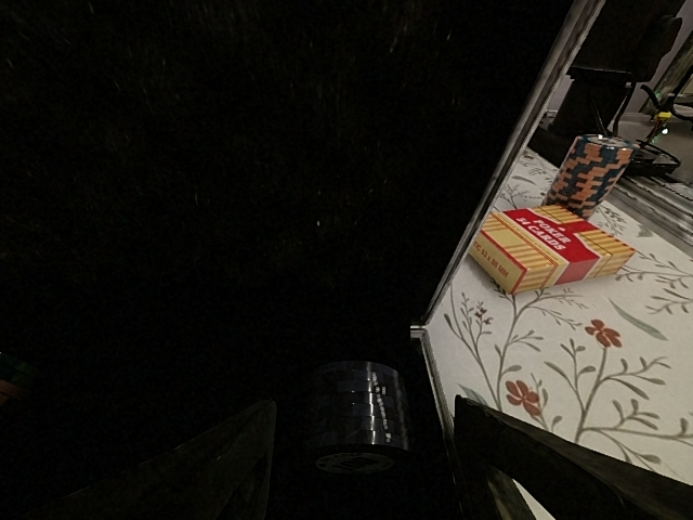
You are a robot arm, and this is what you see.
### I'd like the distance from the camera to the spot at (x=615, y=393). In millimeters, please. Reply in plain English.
Seen from the camera, the spot at (x=615, y=393) lies at a depth of 128 mm.

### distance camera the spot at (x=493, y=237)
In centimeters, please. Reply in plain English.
The spot at (x=493, y=237) sits 18.7 cm from the camera.

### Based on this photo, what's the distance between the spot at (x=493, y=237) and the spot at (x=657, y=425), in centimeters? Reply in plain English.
Taking depth into account, the spot at (x=493, y=237) and the spot at (x=657, y=425) are 11.7 cm apart.

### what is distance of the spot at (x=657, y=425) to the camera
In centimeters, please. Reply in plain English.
The z-distance from the camera to the spot at (x=657, y=425) is 11.8 cm.

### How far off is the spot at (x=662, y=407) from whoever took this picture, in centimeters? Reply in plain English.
The spot at (x=662, y=407) sits 12.4 cm from the camera.

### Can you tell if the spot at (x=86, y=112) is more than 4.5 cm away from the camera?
yes

